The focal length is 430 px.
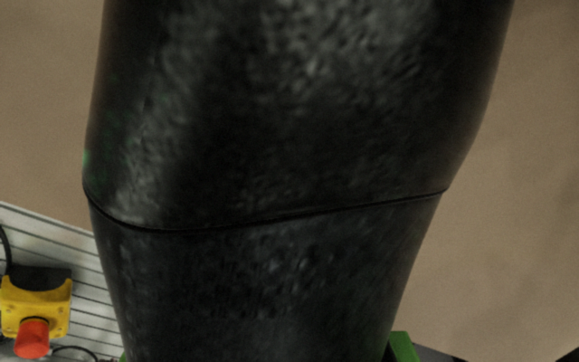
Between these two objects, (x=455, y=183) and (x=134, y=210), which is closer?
(x=134, y=210)

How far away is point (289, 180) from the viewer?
6.0 centimetres

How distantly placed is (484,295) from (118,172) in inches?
22.16

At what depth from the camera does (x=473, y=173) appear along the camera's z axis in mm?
408

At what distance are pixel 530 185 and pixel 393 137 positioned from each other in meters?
0.435

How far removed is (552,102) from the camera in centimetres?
37.3

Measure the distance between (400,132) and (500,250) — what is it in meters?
0.489

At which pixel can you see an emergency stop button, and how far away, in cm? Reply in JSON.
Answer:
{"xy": [22, 302], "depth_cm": 52.2}

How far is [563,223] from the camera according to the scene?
47.7 centimetres

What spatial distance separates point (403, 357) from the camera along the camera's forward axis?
130 millimetres

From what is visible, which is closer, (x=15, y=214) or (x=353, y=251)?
(x=353, y=251)

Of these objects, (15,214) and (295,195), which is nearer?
(295,195)

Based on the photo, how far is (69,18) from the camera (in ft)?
0.883

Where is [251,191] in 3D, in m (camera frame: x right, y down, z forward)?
(-0.005, 0.001, 0.061)

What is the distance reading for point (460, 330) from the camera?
580 millimetres

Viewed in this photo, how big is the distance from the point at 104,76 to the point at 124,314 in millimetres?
47

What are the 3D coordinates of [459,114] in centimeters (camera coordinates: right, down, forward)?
(2.6, -1.0, 6.6)

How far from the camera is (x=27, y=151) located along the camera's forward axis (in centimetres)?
31.9
